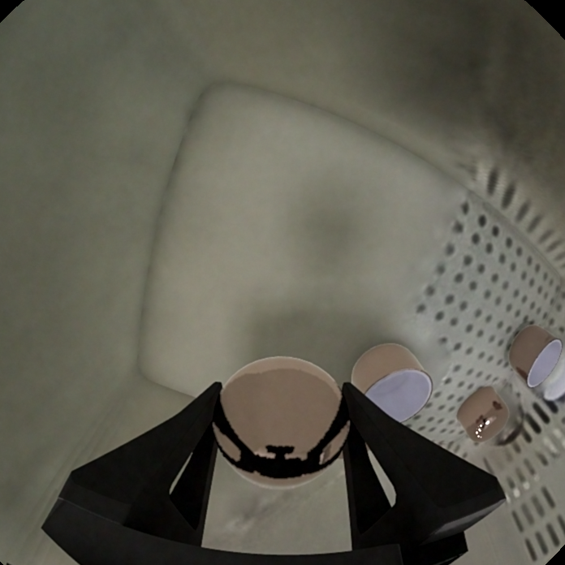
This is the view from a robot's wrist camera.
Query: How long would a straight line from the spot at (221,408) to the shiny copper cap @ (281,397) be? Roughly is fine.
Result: My estimate is 0.02m.
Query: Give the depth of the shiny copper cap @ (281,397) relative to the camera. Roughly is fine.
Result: 0.09m or so.
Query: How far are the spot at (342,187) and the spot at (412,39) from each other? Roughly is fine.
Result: It's about 0.10m.
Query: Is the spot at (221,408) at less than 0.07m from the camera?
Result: No
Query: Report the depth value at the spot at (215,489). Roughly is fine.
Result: That's 0.14m.
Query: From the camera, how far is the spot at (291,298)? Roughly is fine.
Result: Looks like 0.18m.
